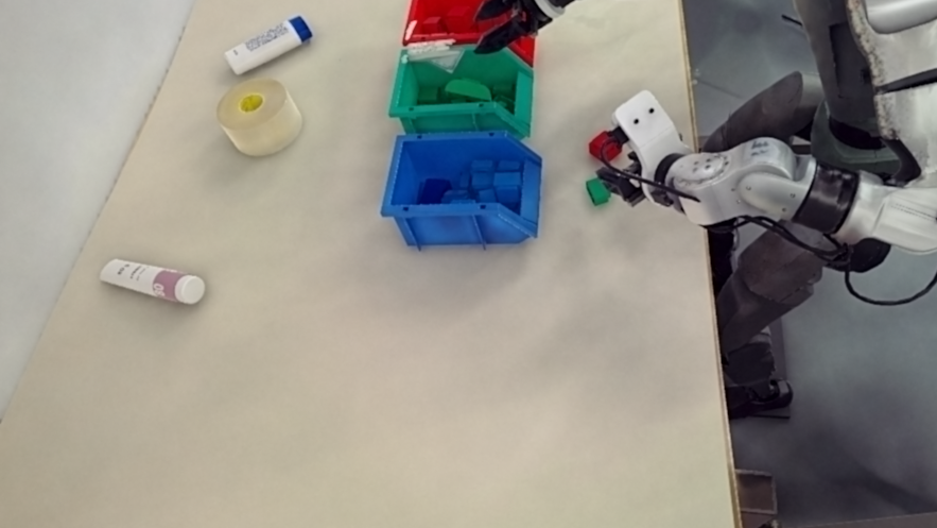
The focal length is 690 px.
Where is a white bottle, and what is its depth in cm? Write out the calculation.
Position in the image: (240, 54)
Opposite edges: (229, 64), (294, 31)
Apparent size = sqrt((294 - 229)^2 + (64 - 31)^2) = 73 px
Physical size: about 11.0 cm
Depth = focal length * physical size / apparent size = 690 * 11.0 / 73 = 104.0 cm
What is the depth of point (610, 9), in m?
1.04
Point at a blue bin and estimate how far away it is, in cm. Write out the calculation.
Position in the image: (413, 154)
Opposite edges: (384, 192), (541, 189)
Apparent size = sqrt((541 - 384)^2 + (192 - 189)^2) = 157 px
Physical size: about 18.5 cm
Depth = focal length * physical size / apparent size = 690 * 18.5 / 157 = 81.3 cm
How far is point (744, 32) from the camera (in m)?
2.09
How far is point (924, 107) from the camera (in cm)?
57.4
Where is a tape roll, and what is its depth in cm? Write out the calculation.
Position in the image: (265, 101)
Opposite edges: (239, 84), (279, 150)
Apparent size = sqrt((279 - 239)^2 + (150 - 84)^2) = 77 px
Physical size: about 11.1 cm
Depth = focal length * physical size / apparent size = 690 * 11.1 / 77 = 99.5 cm
